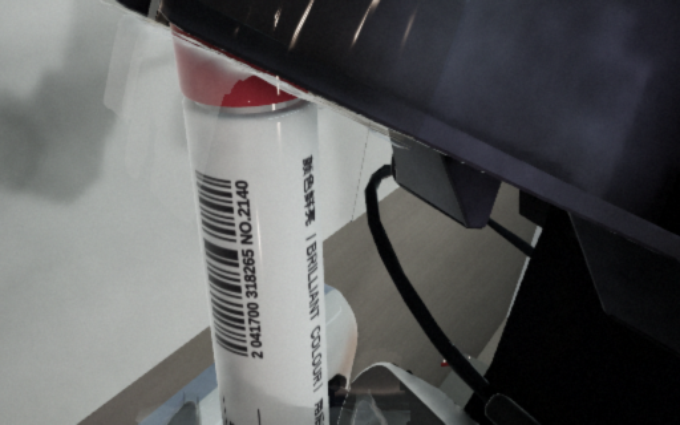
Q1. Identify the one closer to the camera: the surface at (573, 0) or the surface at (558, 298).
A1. surface at (573, 0)

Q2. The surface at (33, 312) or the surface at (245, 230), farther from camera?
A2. surface at (33, 312)

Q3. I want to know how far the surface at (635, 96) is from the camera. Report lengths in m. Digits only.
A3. 0.087

